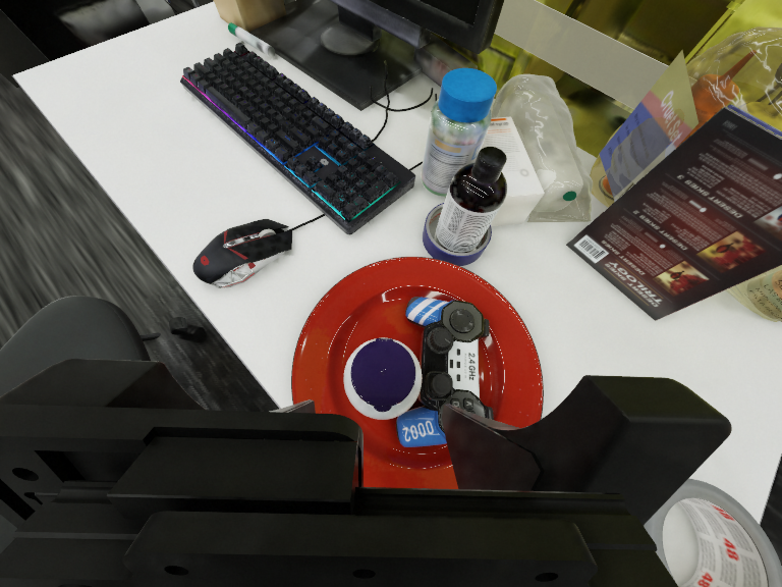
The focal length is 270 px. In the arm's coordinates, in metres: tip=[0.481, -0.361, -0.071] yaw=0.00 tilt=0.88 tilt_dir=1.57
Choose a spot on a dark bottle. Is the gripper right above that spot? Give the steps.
Dark bottle: at (475, 211)
Spot straight below the gripper: (379, 407)
Gap right in the picture ≈ 0.088 m
Gap up in the picture ≈ 0.186 m
Picture right, in the arm's axes = (cos(yaw), sin(yaw)) = (cos(0.00), sin(0.00)) = (1.000, 0.000)
Picture up, in the arm's axes = (-sin(yaw), cos(yaw)) = (0.000, 1.000)
Move = gap right * picture right + gap up * picture up = 0.088 * (1.000, 0.000) + 0.186 * (0.000, 1.000) = (0.088, 0.186) m
Target = tip + move = (0.481, -0.361) + (0.088, 0.186) = (0.569, -0.175) m
Length of the move = sqrt(0.088^2 + 0.186^2) = 0.206 m
Lined up (within 0.02 m)? 0.206 >= 0.02, so no
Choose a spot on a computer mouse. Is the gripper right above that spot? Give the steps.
Computer mouse: at (242, 257)
Spot straight below the gripper: (379, 407)
Gap right in the picture ≈ -0.168 m
Gap up in the picture ≈ 0.158 m
Picture right, in the arm's axes = (cos(yaw), sin(yaw)) = (cos(0.00), sin(0.00)) = (1.000, 0.000)
Picture up, in the arm's axes = (-sin(yaw), cos(yaw)) = (0.000, 1.000)
Move = gap right * picture right + gap up * picture up = -0.168 * (1.000, 0.000) + 0.158 * (0.000, 1.000) = (-0.168, 0.158) m
Target = tip + move = (0.481, -0.361) + (-0.168, 0.158) = (0.313, -0.203) m
Length of the move = sqrt((-0.168)^2 + 0.158^2) = 0.231 m
Lined up (within 0.02 m)? 0.231 >= 0.02, so no
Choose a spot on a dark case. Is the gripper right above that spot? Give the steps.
Dark case: at (727, 184)
Spot straight below the gripper: (379, 407)
Gap right in the picture ≈ 0.314 m
Gap up in the picture ≈ 0.200 m
Picture right, in the arm's axes = (cos(yaw), sin(yaw)) = (cos(0.00), sin(0.00)) = (1.000, 0.000)
Picture up, in the arm's axes = (-sin(yaw), cos(yaw)) = (0.000, 1.000)
Move = gap right * picture right + gap up * picture up = 0.314 * (1.000, 0.000) + 0.200 * (0.000, 1.000) = (0.314, 0.200) m
Target = tip + move = (0.481, -0.361) + (0.314, 0.200) = (0.795, -0.161) m
Length of the move = sqrt(0.314^2 + 0.200^2) = 0.372 m
Lined up (within 0.02 m)? 0.372 >= 0.02, so no
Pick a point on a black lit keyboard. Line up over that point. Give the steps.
Black lit keyboard: at (314, 148)
Spot straight below the gripper: (379, 407)
Gap right in the picture ≈ -0.115 m
Gap up in the picture ≈ 0.354 m
Picture right, in the arm's axes = (cos(yaw), sin(yaw)) = (cos(0.00), sin(0.00)) = (1.000, 0.000)
Picture up, in the arm's axes = (-sin(yaw), cos(yaw)) = (0.000, 1.000)
Move = gap right * picture right + gap up * picture up = -0.115 * (1.000, 0.000) + 0.354 * (0.000, 1.000) = (-0.115, 0.354) m
Target = tip + move = (0.481, -0.361) + (-0.115, 0.354) = (0.366, -0.007) m
Length of the move = sqrt((-0.115)^2 + 0.354^2) = 0.372 m
Lined up before the move (within 0.02 m)? 0.372 >= 0.02, so no
